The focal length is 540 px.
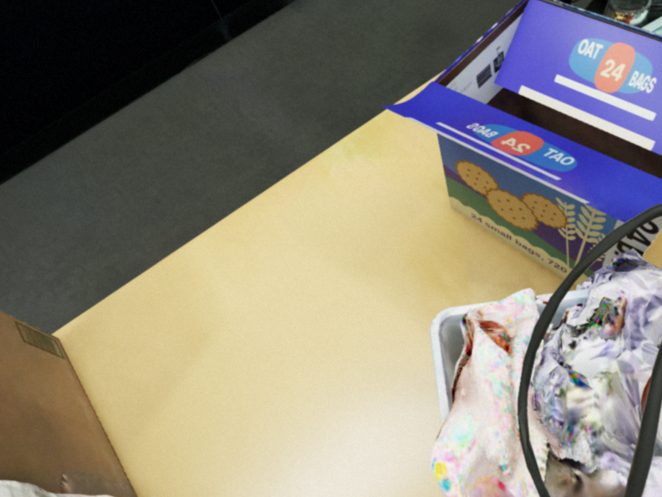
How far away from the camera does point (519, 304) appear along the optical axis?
478mm

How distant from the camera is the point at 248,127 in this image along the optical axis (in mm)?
1952

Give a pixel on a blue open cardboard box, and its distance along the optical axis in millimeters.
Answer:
[531, 143], 465 millimeters

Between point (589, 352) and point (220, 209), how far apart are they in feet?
4.95

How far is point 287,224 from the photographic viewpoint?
0.79 meters

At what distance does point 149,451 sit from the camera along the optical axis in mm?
686

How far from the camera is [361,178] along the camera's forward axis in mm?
795

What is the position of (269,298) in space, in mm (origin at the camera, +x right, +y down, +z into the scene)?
(-82, 67, 742)

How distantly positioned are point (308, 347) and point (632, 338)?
1.246ft

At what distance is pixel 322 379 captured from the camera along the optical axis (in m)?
0.67

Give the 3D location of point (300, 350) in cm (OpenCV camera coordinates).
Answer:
(-3.8, 13.0, 69.5)

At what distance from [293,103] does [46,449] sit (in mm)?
1564

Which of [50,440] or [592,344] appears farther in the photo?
[50,440]

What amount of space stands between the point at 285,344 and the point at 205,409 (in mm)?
126

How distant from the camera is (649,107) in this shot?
510 mm

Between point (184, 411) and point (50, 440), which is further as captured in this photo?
point (184, 411)

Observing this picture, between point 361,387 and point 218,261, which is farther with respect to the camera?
point 218,261

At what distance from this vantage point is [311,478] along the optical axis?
62.1 cm
